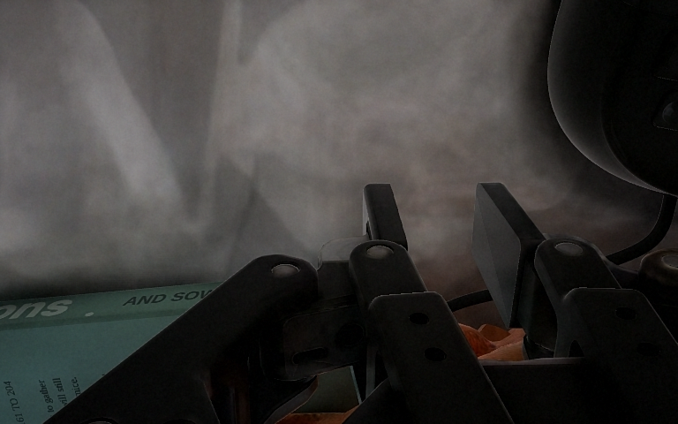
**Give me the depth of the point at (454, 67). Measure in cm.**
19 cm

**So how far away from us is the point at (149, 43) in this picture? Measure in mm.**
185 mm

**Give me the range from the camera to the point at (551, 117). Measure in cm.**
22 cm

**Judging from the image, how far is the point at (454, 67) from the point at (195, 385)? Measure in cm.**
13 cm

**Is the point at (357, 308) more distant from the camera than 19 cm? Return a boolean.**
False

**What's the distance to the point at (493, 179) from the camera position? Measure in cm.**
21 cm

